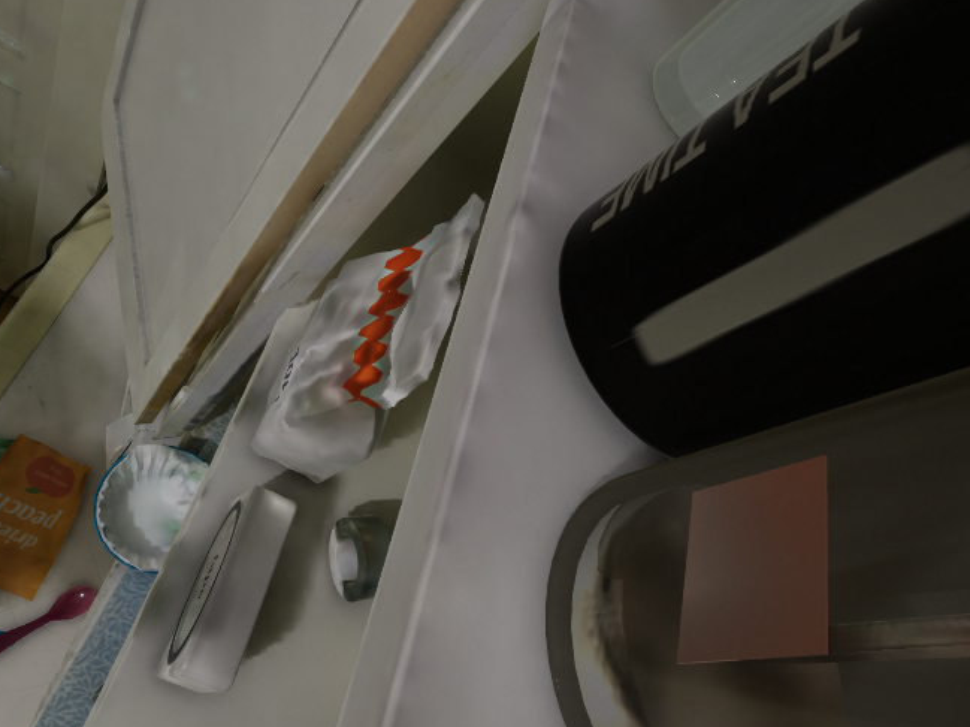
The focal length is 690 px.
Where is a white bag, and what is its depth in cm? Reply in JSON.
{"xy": [350, 401], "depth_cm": 33.5}
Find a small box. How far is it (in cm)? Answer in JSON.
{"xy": [241, 564], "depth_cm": 34.1}
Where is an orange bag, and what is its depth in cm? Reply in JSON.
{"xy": [18, 489], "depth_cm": 89.6}
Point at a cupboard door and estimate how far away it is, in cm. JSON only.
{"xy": [295, 33], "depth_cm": 37.9}
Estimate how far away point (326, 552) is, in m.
0.42
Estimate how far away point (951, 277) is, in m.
0.10
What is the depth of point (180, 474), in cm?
67.5
